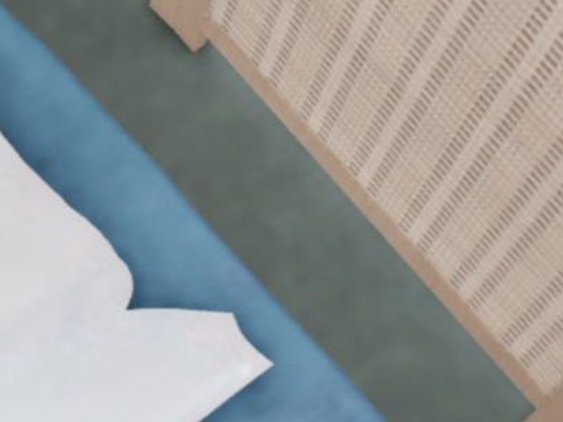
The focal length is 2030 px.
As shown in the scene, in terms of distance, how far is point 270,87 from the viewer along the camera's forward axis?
5.879ft

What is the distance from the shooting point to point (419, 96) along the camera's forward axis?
158.2 cm

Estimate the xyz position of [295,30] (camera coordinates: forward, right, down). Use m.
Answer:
(1.685, 0.011, -0.149)

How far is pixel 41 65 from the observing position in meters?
1.039

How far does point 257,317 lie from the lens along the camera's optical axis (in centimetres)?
101.1

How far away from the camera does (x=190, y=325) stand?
98.2 centimetres

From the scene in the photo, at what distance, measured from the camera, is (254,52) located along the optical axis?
5.835 feet

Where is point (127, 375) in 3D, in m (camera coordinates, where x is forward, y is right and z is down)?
(0.966, -0.073, 0.078)

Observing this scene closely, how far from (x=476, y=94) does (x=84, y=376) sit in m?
0.618

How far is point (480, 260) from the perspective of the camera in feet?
5.497

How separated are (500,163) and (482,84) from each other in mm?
79

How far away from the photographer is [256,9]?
5.644ft

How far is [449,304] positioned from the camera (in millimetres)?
1773

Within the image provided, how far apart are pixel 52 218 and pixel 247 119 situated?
898 millimetres

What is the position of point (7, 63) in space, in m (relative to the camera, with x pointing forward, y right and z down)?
(1.036, -0.140, -0.076)

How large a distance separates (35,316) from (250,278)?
11.8cm
